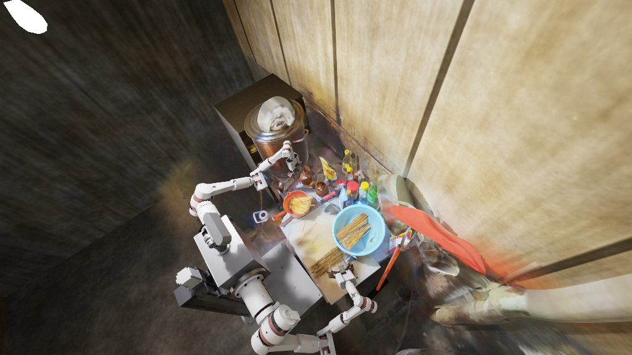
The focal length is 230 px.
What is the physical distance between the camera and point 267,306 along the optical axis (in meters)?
0.905

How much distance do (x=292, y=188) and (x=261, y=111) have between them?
0.650m

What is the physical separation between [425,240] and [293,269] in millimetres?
1084

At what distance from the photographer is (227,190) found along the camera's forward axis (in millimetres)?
1328

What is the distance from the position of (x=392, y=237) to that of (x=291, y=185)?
33.46 inches

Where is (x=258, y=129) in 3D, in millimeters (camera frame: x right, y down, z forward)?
(-373, -316, 1501)

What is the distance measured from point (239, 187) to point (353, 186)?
781 millimetres

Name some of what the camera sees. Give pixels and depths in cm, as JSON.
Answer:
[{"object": "white cutting board", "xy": [327, 239], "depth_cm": 160.3}, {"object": "pot lid", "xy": [249, 127], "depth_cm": 153.5}, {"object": "yellow bag", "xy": [326, 165], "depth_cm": 171.2}, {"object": "red bag", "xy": [453, 243], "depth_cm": 97.9}]

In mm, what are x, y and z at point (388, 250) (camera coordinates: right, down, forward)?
(482, 486, 1527)

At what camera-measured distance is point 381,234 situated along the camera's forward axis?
147.7 cm

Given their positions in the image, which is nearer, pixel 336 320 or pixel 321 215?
pixel 336 320

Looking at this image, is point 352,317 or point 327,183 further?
point 327,183

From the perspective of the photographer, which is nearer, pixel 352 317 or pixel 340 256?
pixel 352 317

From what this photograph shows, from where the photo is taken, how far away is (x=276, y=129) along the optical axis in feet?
4.829

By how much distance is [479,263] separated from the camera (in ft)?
3.199

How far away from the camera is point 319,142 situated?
213.1 centimetres

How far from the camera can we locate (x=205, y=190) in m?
1.195

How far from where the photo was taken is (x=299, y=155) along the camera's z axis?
1675 millimetres
